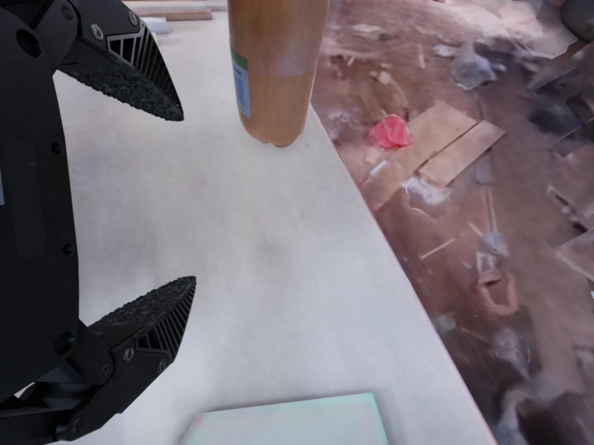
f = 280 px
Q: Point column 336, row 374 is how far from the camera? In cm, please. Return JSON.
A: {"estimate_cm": 22.2}
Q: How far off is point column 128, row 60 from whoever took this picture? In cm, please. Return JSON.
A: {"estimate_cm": 11.5}
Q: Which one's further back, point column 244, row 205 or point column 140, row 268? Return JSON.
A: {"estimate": "point column 244, row 205"}
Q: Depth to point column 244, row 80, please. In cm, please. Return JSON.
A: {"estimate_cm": 27.6}
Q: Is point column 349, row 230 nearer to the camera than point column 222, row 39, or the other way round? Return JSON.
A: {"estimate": "point column 349, row 230"}
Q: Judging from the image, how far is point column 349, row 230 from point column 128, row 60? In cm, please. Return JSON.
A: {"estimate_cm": 23.3}
